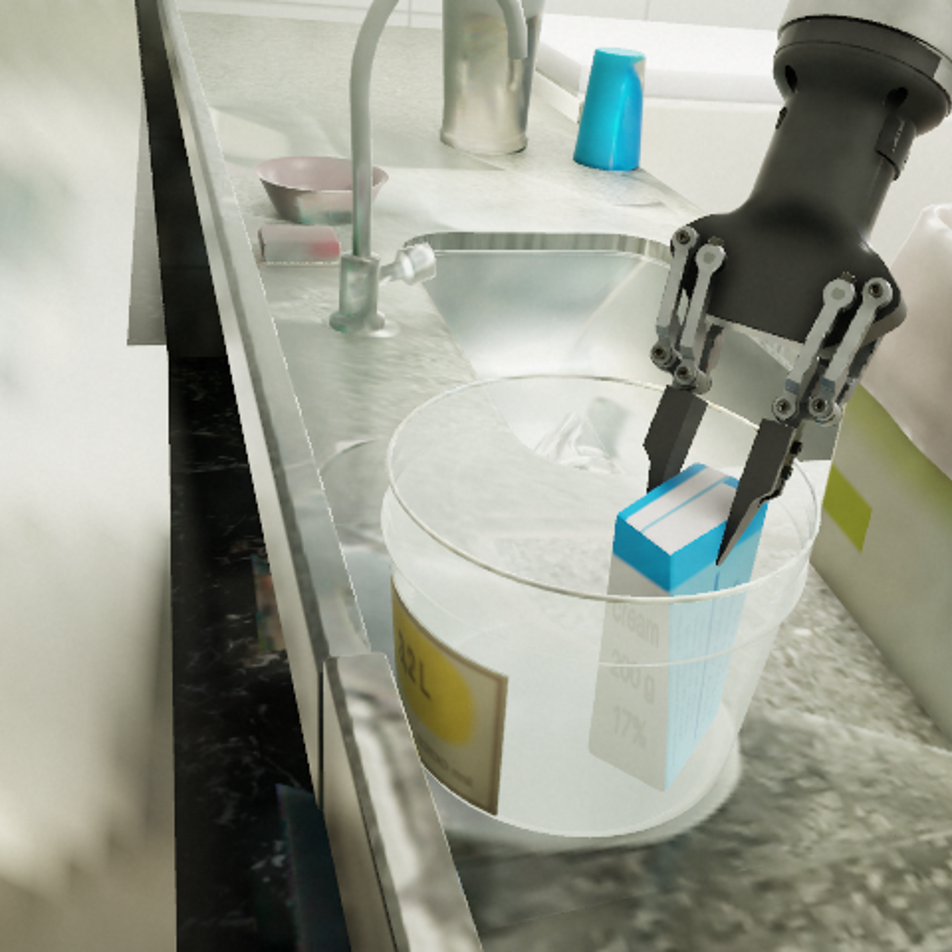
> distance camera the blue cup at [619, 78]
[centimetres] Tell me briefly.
It's 138.5 centimeters away.
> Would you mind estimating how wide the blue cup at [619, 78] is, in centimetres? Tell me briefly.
Something like 8.2 centimeters.
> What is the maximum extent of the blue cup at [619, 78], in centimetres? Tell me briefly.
Somewhere around 15.7 centimeters.
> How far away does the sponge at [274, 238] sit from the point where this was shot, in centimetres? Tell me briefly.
Its depth is about 98.1 centimeters.
